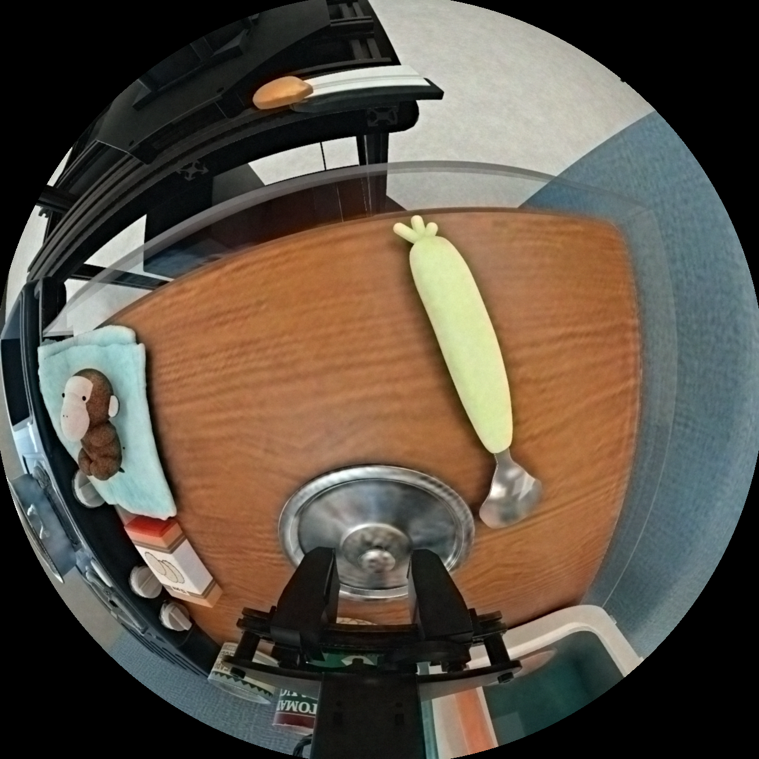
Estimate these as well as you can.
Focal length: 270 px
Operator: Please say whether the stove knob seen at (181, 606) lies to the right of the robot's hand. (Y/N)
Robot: N
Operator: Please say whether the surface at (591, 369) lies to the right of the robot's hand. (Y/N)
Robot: Y
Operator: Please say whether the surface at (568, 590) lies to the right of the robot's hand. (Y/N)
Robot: Y
